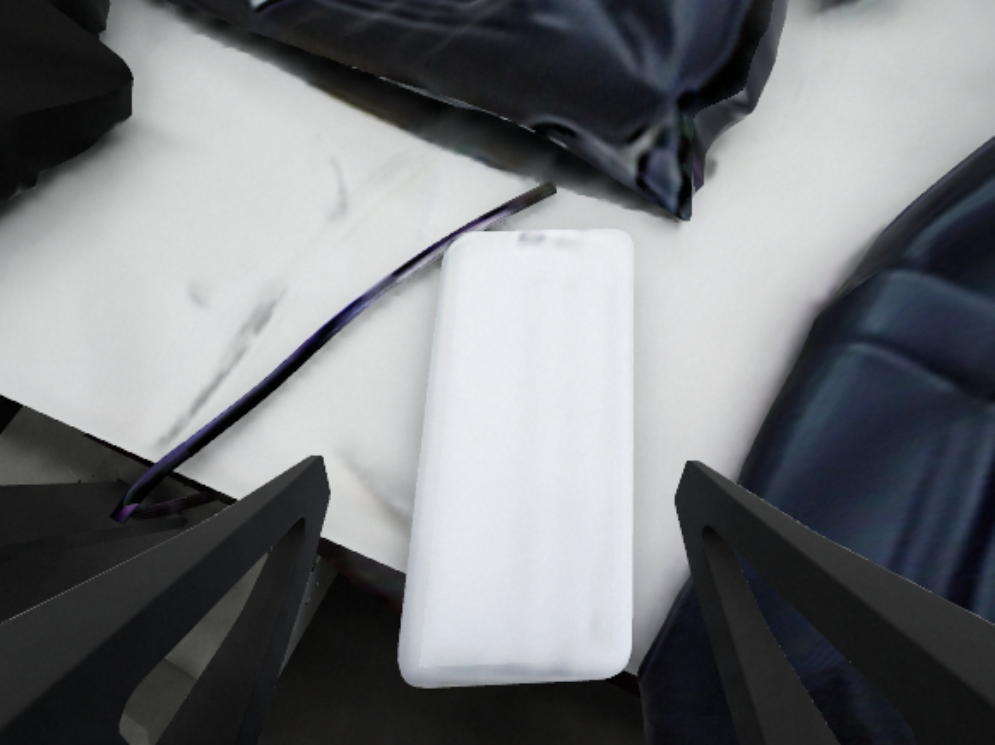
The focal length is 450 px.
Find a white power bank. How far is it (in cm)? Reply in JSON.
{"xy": [483, 595], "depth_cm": 13.6}
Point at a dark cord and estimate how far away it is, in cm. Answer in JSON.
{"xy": [297, 357], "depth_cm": 17.2}
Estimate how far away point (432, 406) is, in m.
0.151
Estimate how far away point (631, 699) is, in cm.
79.4
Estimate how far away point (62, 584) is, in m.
0.463
